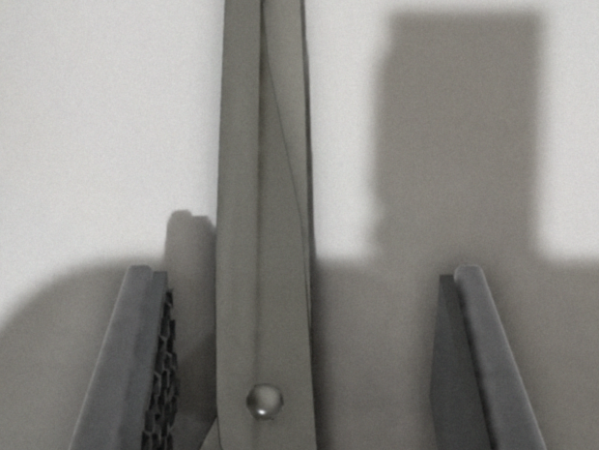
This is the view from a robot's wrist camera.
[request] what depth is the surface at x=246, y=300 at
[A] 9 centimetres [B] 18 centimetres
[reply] [B] 18 centimetres
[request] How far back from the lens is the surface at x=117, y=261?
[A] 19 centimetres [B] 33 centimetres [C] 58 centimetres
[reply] [A] 19 centimetres
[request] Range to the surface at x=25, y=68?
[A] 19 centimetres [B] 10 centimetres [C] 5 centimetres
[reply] [A] 19 centimetres
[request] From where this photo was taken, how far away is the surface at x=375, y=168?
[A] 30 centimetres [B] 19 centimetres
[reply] [B] 19 centimetres
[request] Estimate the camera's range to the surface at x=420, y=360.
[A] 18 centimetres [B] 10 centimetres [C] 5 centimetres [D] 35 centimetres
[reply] [A] 18 centimetres
